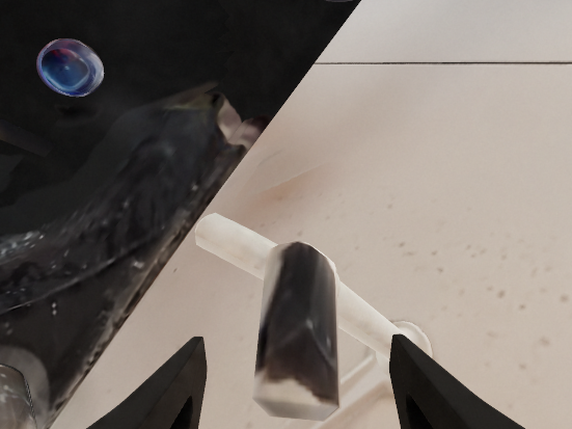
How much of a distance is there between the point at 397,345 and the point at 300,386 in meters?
0.029

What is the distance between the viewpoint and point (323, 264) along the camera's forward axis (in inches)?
4.76

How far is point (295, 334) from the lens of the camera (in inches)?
3.96

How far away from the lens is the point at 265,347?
4.06 inches

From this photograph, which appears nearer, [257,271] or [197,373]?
[197,373]

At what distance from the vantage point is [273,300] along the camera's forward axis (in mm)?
108

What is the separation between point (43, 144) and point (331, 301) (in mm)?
498

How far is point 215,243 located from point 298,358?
0.050 m

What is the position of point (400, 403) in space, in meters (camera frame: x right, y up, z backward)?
(0.031, -0.051, -0.098)

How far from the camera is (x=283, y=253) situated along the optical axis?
115 mm

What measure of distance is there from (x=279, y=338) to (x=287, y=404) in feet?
0.052

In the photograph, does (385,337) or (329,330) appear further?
(385,337)

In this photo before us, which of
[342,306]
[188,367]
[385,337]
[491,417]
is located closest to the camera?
[491,417]

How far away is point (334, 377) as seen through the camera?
107mm

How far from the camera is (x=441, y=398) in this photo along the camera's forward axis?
0.072m

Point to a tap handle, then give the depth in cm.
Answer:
(293, 323), 10.2 cm

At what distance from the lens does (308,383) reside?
96 mm

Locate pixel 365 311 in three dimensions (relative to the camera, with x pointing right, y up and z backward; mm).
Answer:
(37, -44, -164)
